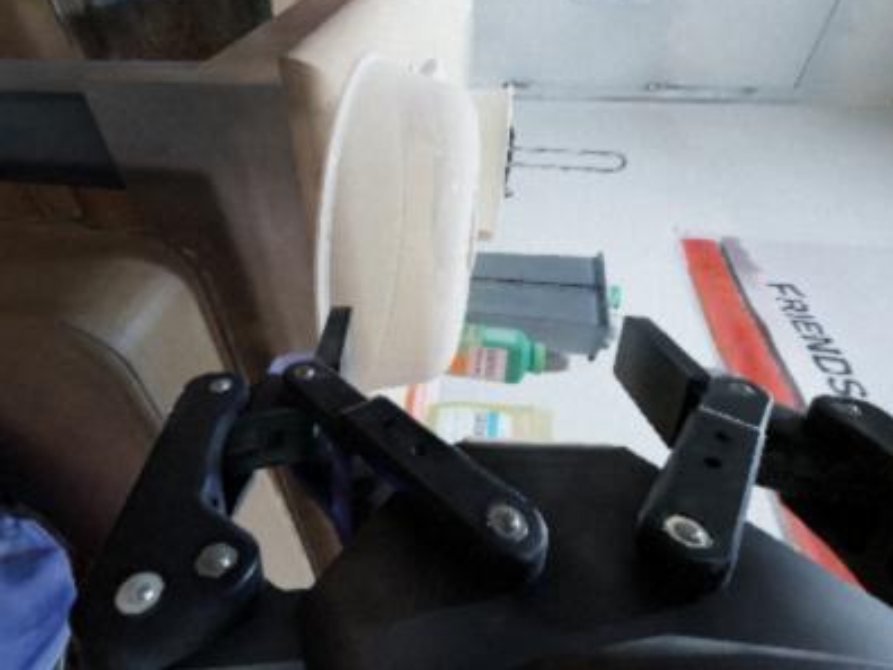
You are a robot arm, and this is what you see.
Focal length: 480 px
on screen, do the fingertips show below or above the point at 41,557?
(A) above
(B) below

(A) above

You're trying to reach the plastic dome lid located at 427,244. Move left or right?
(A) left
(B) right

(A) left

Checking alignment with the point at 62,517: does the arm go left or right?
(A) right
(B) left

(B) left

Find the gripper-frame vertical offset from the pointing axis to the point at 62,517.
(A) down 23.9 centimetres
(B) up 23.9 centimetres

(A) down 23.9 centimetres

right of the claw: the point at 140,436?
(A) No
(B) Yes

(A) No

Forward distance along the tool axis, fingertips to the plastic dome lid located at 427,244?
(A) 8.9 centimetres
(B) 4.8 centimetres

(B) 4.8 centimetres

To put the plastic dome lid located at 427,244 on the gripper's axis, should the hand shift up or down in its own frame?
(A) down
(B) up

(B) up

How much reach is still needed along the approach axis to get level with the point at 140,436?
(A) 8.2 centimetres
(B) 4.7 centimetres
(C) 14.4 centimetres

(B) 4.7 centimetres

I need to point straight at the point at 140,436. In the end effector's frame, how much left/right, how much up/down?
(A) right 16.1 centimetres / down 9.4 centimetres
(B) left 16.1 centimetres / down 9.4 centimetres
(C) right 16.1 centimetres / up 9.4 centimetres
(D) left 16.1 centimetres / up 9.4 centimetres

(B) left 16.1 centimetres / down 9.4 centimetres

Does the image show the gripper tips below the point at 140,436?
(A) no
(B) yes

(A) no

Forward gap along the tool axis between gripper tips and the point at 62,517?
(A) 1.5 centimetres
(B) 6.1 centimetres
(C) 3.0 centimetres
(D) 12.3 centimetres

(D) 12.3 centimetres

